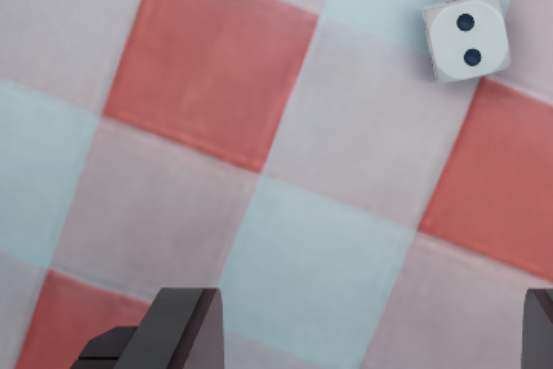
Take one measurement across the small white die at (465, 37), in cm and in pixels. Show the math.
Physical size ~ 1.7 cm
Opposite edges: (428, 45), (505, 29)
Size in the image = sqrt((505 - 428)**2 + (45 - 29)**2) = 79 px
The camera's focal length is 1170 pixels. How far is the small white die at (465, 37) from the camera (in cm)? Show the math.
Depth = focal length * physical size / size in the image = 1170 * 1.7 / 79 = 25.2 cm
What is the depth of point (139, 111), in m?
0.280
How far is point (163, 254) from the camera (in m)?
0.288
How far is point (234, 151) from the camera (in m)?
0.281
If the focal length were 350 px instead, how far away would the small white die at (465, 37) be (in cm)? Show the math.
Depth = focal length * physical size / size in the image = 350 * 1.7 / 79 = 7.5 cm
